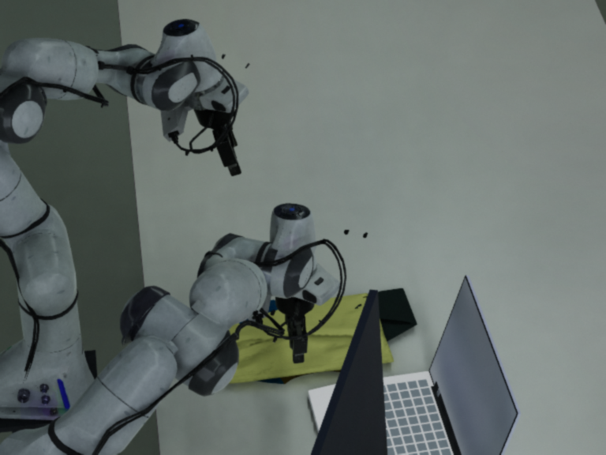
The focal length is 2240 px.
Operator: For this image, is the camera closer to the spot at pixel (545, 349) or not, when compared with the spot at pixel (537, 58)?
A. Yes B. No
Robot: A.
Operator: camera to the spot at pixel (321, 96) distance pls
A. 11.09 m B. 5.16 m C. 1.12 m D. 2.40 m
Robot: B.
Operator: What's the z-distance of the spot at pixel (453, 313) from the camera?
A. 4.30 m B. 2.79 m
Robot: A.
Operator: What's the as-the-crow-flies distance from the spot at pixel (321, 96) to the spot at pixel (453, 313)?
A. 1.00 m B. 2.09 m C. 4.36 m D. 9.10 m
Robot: A.
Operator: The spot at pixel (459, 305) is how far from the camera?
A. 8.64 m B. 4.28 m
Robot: B.
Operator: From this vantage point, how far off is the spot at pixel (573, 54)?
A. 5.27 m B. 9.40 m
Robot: A.
